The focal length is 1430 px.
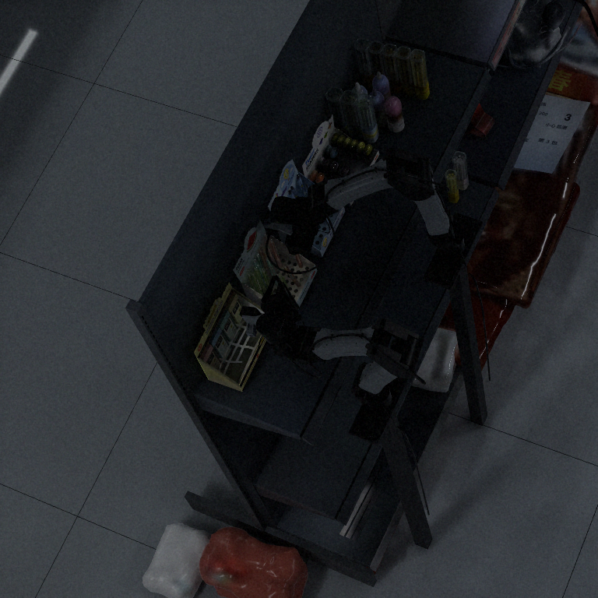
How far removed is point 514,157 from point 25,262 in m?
1.913

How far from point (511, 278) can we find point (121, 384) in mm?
1426

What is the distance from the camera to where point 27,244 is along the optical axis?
17.743 ft

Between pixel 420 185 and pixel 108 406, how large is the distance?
2060 mm

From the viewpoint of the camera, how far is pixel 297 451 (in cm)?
424.9

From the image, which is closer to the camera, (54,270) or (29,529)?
(29,529)

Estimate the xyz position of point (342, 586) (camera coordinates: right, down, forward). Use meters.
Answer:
(0.140, 0.932, 4.618)

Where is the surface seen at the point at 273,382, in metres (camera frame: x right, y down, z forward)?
(-0.065, 0.214, 3.652)

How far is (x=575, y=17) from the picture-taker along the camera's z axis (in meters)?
4.816

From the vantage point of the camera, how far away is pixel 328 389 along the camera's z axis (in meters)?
3.622

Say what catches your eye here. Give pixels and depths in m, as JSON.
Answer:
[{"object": "white display box", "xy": [318, 138], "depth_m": 3.821}]

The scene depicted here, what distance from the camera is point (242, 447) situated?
4.083 meters

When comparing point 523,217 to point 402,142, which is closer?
point 402,142

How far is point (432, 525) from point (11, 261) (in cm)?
190.4

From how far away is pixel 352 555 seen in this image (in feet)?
14.760

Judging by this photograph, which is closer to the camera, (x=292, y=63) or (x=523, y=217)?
(x=292, y=63)

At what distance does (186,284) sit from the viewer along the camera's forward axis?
3426 mm

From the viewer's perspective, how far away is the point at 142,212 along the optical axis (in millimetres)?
5382
